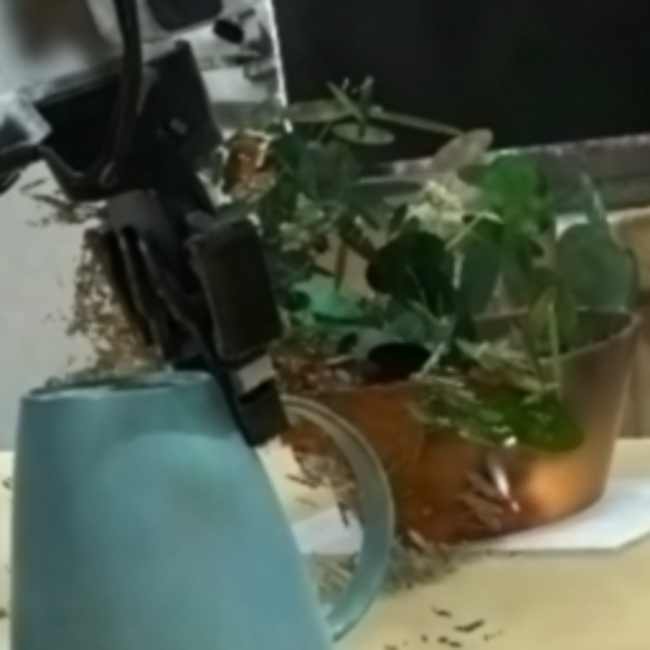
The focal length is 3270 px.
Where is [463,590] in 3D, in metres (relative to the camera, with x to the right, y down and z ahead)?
(0.071, 0.136, 1.672)

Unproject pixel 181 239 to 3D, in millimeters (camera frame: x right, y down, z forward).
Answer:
(-61, -36, 1396)

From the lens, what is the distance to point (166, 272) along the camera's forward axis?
4.631 feet

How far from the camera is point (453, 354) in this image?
1.738m

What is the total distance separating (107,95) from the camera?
138.4cm

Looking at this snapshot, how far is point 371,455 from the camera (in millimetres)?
1469

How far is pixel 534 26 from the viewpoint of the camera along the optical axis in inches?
131.75

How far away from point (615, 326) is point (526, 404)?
14.3 cm

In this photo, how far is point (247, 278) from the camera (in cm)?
138.1

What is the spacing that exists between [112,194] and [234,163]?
0.359 m

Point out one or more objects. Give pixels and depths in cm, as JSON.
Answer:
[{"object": "plant", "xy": [547, 374], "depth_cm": 172.7}, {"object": "white paper sheet", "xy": [618, 519], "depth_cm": 175.5}, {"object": "blue watering can", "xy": [128, 498], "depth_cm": 138.4}]

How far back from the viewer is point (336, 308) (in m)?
1.775

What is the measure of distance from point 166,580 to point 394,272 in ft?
1.430

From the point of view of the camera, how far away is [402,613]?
164.9cm
